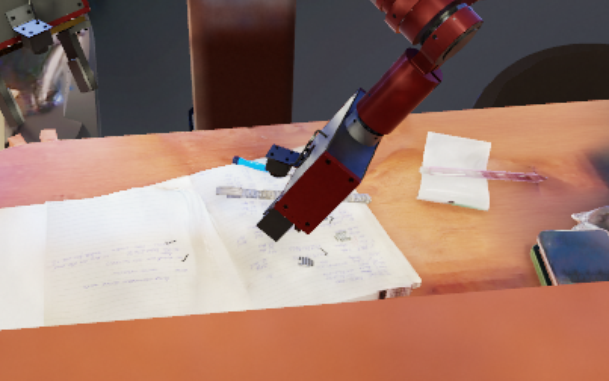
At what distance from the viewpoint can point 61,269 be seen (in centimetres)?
92.2

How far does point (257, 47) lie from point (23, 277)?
19.52 inches

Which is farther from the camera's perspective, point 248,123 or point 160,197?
point 248,123

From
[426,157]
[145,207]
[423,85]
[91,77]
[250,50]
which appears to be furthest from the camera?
[250,50]

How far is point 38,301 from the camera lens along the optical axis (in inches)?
35.29

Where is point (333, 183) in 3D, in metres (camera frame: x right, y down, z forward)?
(0.026, -0.006, 0.811)

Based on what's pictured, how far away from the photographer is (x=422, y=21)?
0.769 metres

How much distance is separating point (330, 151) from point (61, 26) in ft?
1.028

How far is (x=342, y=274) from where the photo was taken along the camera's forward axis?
3.072 feet

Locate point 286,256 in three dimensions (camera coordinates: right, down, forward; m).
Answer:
(-0.020, 0.070, 0.947)

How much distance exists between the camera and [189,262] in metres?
0.932

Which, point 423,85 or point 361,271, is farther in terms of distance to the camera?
point 361,271

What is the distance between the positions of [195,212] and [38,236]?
0.179 m

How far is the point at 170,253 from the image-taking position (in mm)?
939

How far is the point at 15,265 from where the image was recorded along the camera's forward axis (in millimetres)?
931

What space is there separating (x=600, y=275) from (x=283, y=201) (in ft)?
1.121

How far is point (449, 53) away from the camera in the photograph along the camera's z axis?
2.570ft
